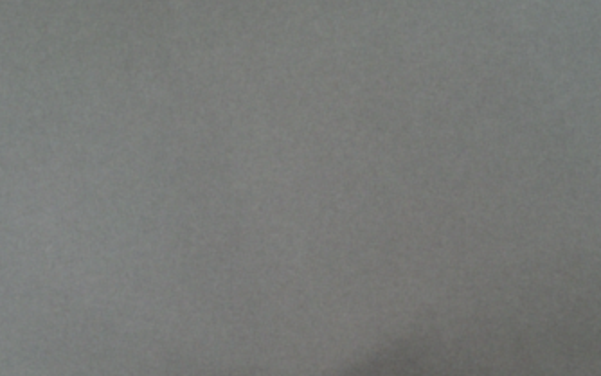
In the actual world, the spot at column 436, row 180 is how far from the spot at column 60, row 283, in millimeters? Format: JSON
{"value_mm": 132}
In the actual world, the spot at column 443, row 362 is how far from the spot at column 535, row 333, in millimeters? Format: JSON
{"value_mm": 33}
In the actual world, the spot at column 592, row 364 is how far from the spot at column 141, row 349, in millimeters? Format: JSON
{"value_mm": 153}
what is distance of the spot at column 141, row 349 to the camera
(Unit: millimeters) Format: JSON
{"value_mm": 432}
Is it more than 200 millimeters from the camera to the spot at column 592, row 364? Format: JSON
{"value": true}
